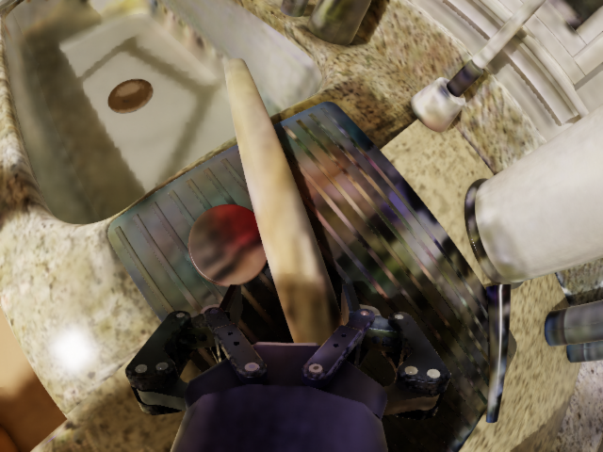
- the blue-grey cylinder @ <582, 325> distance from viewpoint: 10.1 inches
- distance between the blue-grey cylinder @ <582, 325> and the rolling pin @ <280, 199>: 18.8 inches
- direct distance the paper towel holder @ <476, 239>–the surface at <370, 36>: 14.5 inches
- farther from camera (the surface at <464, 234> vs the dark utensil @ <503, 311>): The surface at <464, 234>
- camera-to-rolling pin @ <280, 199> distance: 8.1 inches
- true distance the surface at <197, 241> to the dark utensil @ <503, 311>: 13.0 inches
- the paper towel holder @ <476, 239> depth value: 12.6 inches
